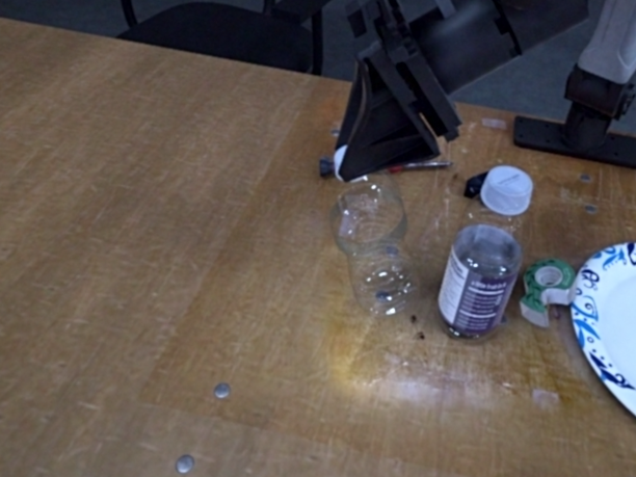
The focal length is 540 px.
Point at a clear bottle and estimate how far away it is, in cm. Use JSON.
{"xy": [381, 266], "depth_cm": 46.9}
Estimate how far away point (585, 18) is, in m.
0.344
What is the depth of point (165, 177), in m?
0.673
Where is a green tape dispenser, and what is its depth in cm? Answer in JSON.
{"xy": [537, 303], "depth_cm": 54.8}
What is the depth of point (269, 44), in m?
1.489
